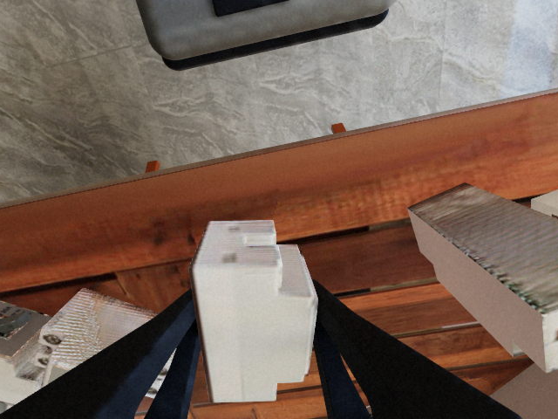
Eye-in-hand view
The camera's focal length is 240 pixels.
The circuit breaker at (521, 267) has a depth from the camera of 0.093 m.
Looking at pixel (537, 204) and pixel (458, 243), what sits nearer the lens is pixel (458, 243).
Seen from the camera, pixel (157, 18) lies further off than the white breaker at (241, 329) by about 0.309 m.
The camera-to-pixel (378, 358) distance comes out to 0.058 m.
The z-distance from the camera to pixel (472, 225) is 0.118 m.
